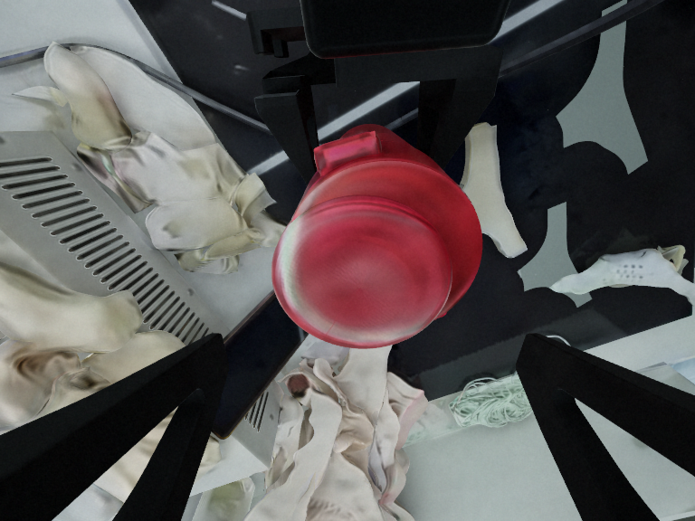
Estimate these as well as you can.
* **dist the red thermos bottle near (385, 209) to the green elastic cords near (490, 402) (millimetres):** 455
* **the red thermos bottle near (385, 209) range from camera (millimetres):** 79
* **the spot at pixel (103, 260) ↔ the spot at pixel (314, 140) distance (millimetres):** 219
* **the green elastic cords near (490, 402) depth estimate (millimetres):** 418
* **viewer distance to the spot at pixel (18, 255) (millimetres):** 198
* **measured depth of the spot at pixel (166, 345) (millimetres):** 237
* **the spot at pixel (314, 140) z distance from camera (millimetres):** 178
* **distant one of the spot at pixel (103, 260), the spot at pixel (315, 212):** spot at pixel (103, 260)
